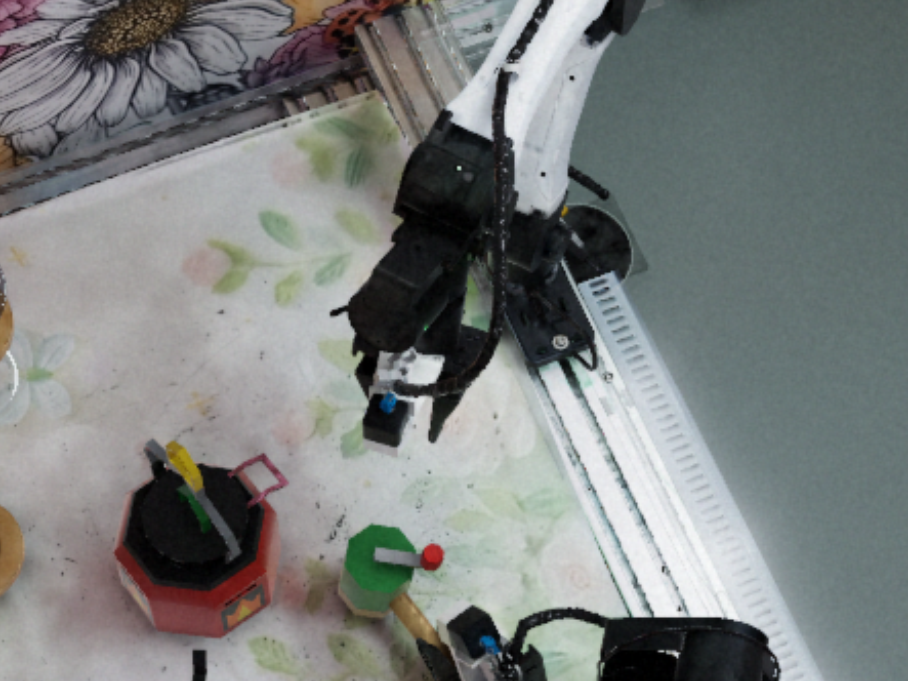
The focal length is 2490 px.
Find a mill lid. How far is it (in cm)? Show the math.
Pixel: (386, 569)
Edge pixels: (346, 555), (436, 568)
Span in pixels = √((436 − 346)² + (568 − 555)²) = 91 px
Real span ≈ 8.0 cm
Depth = focal length × real span ÷ span in pixels = 2490 × 8.0 ÷ 91 = 218.9 cm
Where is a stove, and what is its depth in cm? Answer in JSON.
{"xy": [255, 571], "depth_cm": 213.0}
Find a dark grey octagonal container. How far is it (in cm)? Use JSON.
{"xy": [160, 456], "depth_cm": 206.1}
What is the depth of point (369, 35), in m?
2.470
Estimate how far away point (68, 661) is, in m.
2.172
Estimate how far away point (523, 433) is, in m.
2.299
